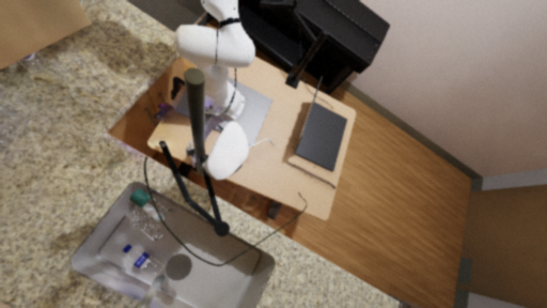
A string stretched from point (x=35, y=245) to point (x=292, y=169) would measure ninety-seven centimetres.
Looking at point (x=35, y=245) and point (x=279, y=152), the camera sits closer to point (x=35, y=245).
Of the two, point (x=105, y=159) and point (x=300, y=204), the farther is point (x=300, y=204).
